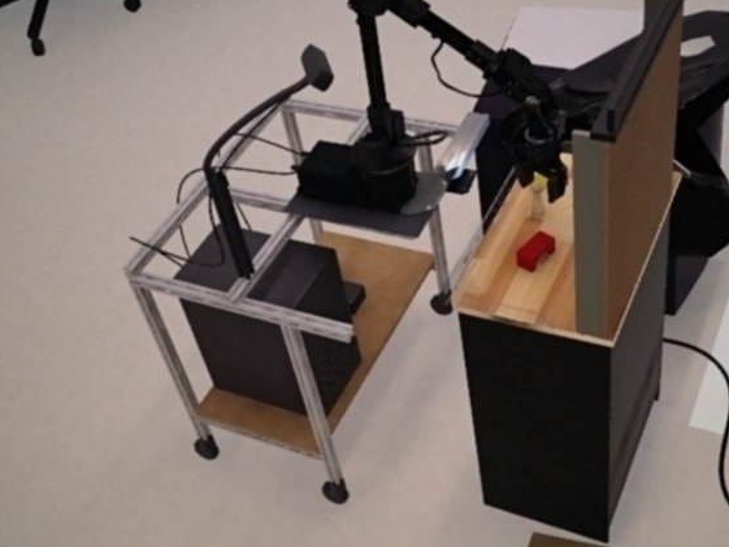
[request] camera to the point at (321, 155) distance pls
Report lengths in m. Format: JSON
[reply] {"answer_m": 1.7}
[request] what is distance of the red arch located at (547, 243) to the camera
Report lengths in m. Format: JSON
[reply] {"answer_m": 1.5}
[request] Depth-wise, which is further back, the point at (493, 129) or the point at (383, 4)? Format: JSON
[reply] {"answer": "point at (493, 129)"}
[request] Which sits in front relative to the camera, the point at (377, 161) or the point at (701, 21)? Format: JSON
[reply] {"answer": "point at (377, 161)"}
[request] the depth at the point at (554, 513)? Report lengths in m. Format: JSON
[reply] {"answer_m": 1.8}
